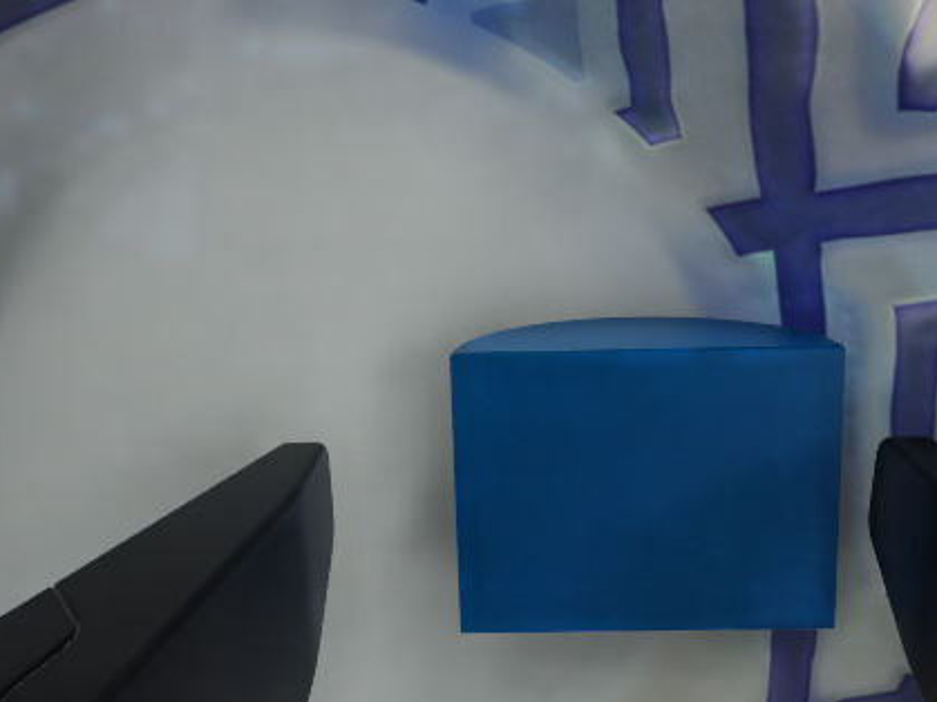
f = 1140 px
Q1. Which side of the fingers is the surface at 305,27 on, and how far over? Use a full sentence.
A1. The side offset from the fingertips to the surface at 305,27 works out to 1 in to the left.

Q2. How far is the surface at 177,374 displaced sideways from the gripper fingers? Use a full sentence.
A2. Taken left-right from the claw, the surface at 177,374 is located 2 in to the left.

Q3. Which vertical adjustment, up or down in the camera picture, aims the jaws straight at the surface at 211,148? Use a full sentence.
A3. In the camera picture, the jaws need to travel toward the surface at 211,148 by going up.

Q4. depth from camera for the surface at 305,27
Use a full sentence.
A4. Seen from the camera, the surface at 305,27 lies at a depth of 4 in.

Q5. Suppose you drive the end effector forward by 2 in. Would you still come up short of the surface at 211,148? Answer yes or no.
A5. No

